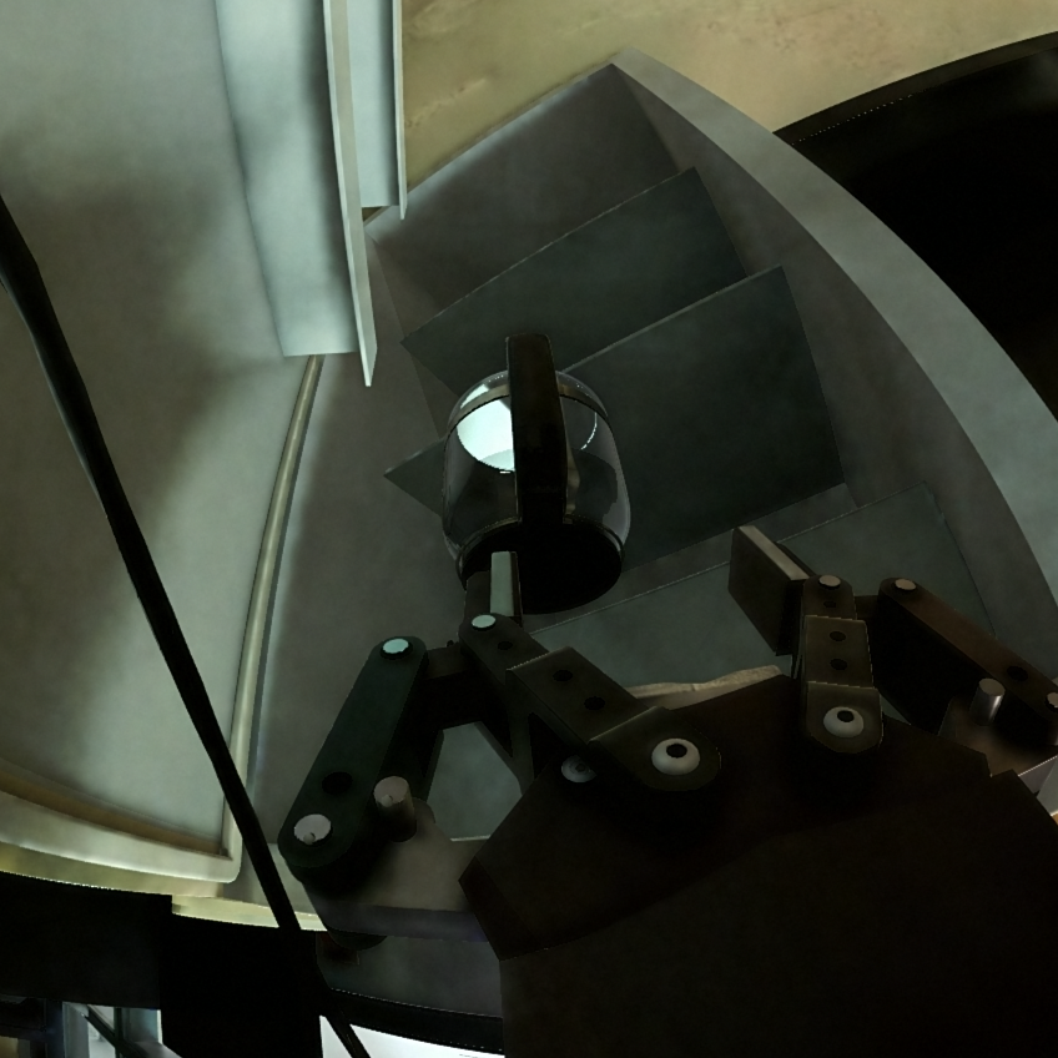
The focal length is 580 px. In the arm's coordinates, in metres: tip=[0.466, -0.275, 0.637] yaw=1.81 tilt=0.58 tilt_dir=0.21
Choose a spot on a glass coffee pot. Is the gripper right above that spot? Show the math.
Glass coffee pot: at (555, 513)
Going straight down, the gripper lands at: (504, 75)
Gap right in the image: about -0.009 m, after correcting for the viewing angle (in raw pixels, the point is right of the landing spot)
Gap up in the image: about -0.137 m
Image right, in the arm's axes = (cos(yaw), sin(yaw)) = (cos(1.81), sin(1.81)) = (-0.237, 0.972)
Image up, in the arm's axes = (-sin(yaw), cos(yaw)) = (-0.972, -0.237)
Move = gap right * image right + gap up * image up = -0.009 * (-0.237, 0.972) + (-0.137) * (-0.972, -0.237) = (0.135, 0.024) m
Goal = tip + move = (0.466, -0.275) + (0.135, 0.024) = (0.601, -0.251) m
Length of the move = sqrt(0.135^2 + 0.024^2) = 0.137 m
Lined up (within 0.02 m)? 0.137 >= 0.02, so no
